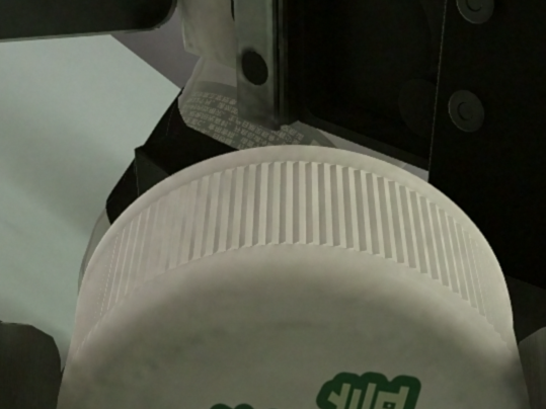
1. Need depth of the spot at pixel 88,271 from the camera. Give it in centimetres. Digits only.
8.2
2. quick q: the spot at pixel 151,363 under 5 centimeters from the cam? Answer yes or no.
no
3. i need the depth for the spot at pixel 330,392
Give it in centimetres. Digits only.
7.0
